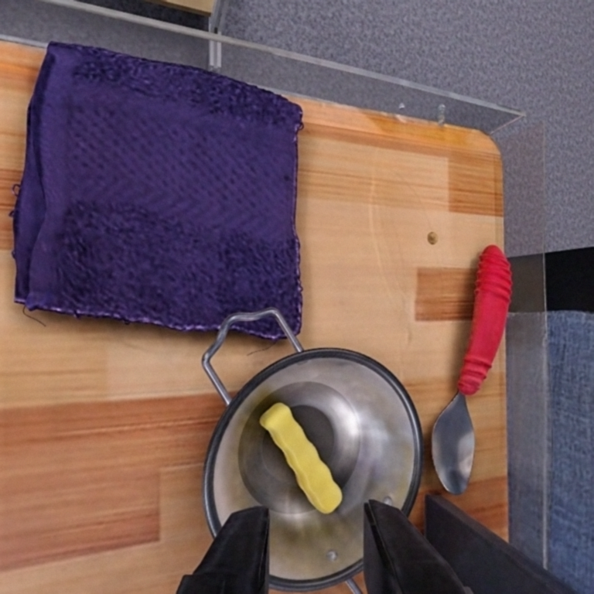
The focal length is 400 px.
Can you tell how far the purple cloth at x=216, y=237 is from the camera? 6.5 inches
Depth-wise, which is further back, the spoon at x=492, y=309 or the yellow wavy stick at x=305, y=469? the spoon
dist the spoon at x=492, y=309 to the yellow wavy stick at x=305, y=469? 5.1 inches
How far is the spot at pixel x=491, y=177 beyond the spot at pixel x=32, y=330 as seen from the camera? 3.2 inches
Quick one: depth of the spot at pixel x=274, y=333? 6.9 inches
